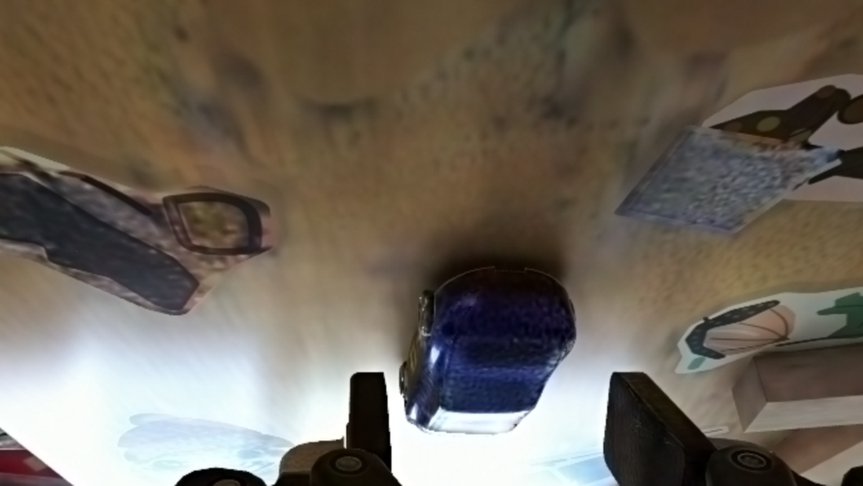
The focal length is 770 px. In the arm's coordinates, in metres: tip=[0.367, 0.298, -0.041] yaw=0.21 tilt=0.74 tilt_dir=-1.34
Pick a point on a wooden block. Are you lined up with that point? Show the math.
Wooden block: pixel (858, 372)
Where the gripper would land if it went straight down: (488, 370)
Error right in the image ≈ 0.107 m
Error up in the image ≈ -0.030 m
Image right, in the arm's axes = (cos(yaw), sin(yaw)) = (cos(0.21), sin(0.21)) = (0.978, 0.208)
Image up, in the arm's axes = (-sin(yaw), cos(yaw)) = (-0.208, 0.978)
Move = error right × image right + error up × image up = 0.107 × (0.978, 0.208) + (-0.030) × (-0.208, 0.978) = (0.111, -0.007) m
Goal = tip + move = (0.367, 0.298) + (0.111, -0.007) = (0.478, 0.291) m
Distance to move = √(0.111² + (-0.007)²) = 0.111 m
Lined up (within 0.02 m)? 0.111 ≥ 0.02, so no
